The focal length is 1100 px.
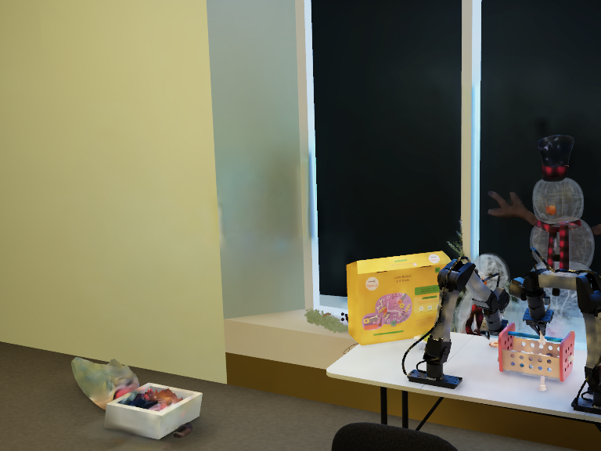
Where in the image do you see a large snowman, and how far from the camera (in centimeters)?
(577, 246), 498.8 centimeters

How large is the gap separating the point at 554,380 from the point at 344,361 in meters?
0.81

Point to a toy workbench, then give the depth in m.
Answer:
[505,341], 4.151 m

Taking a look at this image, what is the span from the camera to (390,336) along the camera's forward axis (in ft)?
14.78

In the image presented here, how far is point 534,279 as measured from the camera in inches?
153.10

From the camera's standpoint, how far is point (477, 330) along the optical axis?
5.24 metres

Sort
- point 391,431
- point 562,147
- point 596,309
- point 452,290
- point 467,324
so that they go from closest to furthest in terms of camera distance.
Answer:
point 391,431 → point 596,309 → point 452,290 → point 562,147 → point 467,324

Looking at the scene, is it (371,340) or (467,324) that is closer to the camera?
(371,340)

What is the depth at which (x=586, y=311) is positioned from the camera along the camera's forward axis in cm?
371.2

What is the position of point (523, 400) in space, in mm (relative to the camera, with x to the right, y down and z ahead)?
(793, 623, 3905)

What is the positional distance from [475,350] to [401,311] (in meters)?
0.34

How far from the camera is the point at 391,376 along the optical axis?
4.16 meters

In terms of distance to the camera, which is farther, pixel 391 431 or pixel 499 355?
pixel 499 355

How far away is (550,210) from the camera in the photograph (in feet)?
16.30

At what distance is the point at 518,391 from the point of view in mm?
3979

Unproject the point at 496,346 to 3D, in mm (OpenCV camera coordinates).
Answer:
(788, 486, 4407)

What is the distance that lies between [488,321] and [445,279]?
1.246 ft

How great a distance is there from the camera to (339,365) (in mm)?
4283

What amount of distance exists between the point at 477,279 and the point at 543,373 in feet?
1.39
